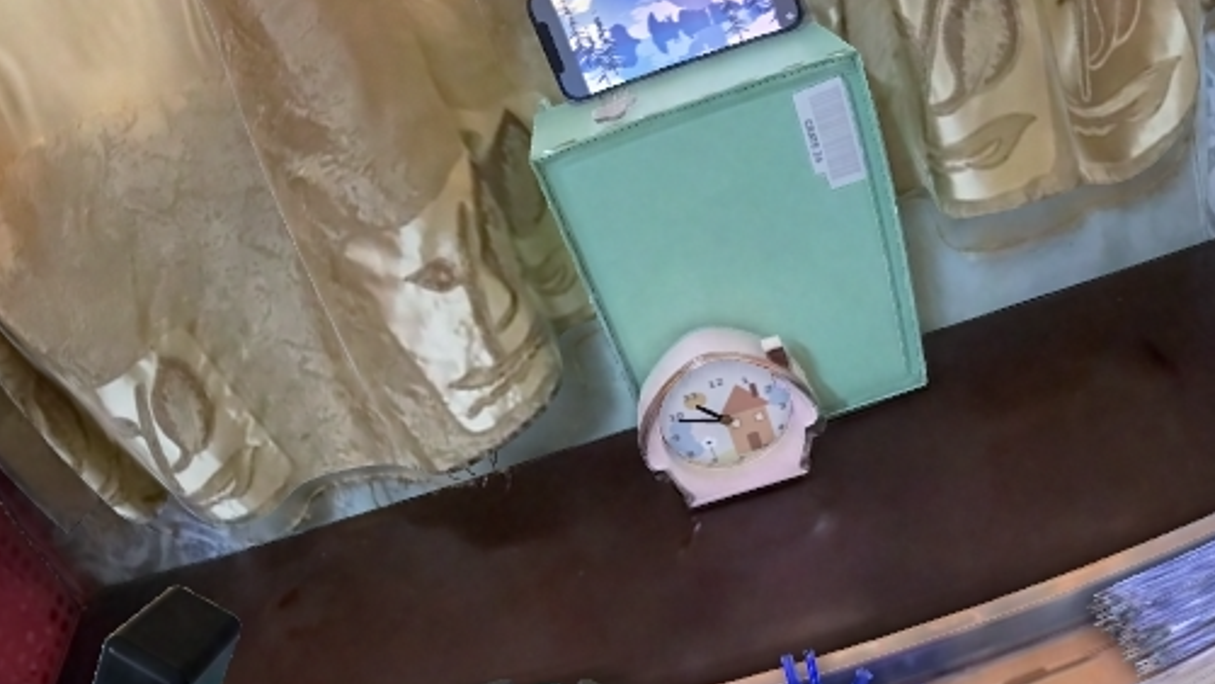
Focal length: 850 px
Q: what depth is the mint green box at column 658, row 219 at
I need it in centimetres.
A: It's about 49 cm away.
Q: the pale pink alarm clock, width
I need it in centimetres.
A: Probably around 11 cm.
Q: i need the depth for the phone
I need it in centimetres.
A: 49 cm, roughly.
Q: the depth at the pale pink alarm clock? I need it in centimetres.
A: 53 cm or so.
